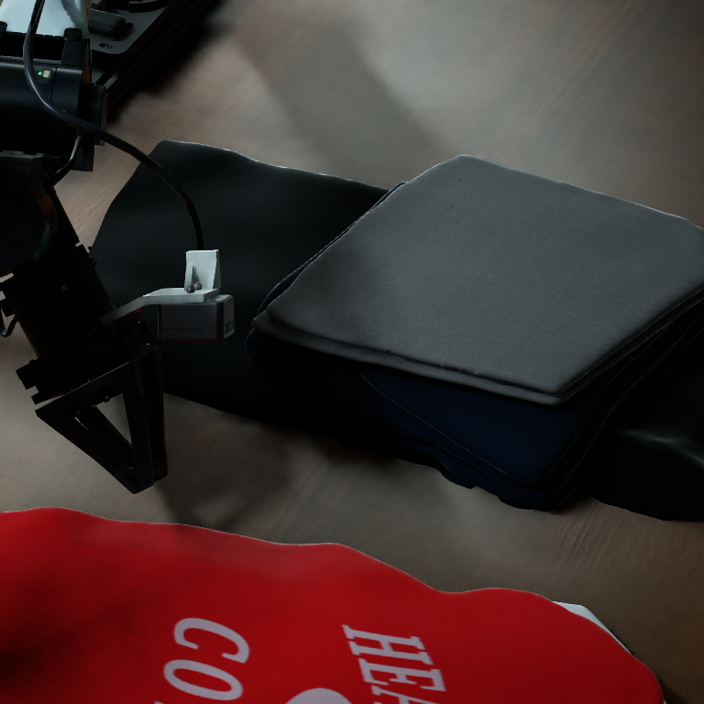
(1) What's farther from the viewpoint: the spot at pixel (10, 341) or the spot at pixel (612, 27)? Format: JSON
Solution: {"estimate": "spot at pixel (612, 27)"}
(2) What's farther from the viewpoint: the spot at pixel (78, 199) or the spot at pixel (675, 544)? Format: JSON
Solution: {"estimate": "spot at pixel (78, 199)"}
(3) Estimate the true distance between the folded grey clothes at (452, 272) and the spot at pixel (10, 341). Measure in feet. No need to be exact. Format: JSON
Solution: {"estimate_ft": 1}
